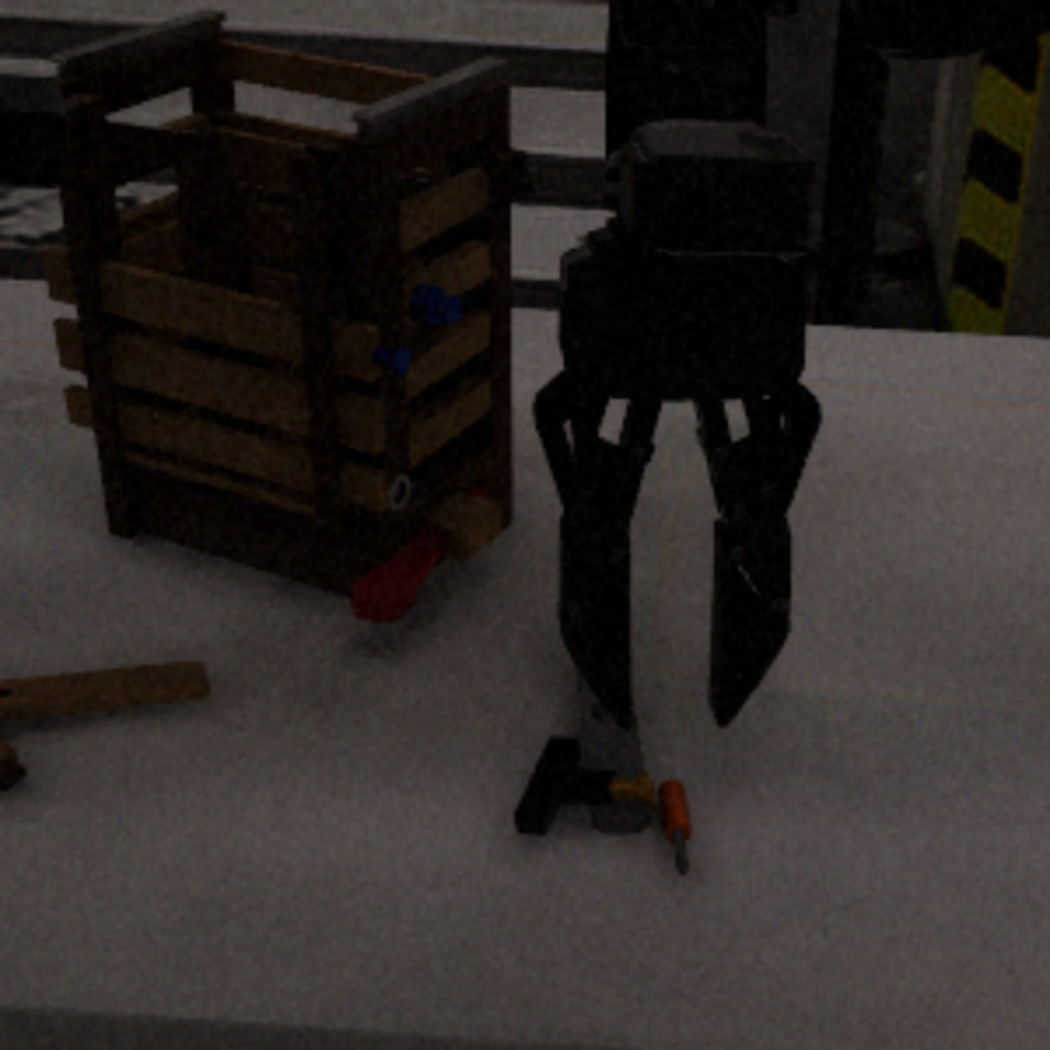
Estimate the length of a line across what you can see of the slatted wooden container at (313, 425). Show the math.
Physical size ≈ 15.5 cm
Opposite edges: (201, 482), (270, 137)
Size in the image = √((270 − 201)² + (482 − 137)²) = 352 px
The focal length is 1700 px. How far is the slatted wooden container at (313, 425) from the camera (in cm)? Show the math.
Distance = focal length × physical size / size in the image = 1700 × 15.5 / 352 = 74.9 cm
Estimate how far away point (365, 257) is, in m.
0.656
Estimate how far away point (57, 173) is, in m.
0.556
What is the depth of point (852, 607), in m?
0.770
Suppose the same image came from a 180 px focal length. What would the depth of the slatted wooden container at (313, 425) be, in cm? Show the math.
Distance = focal length × physical size / size in the image = 180 × 15.5 / 352 = 7.9 cm
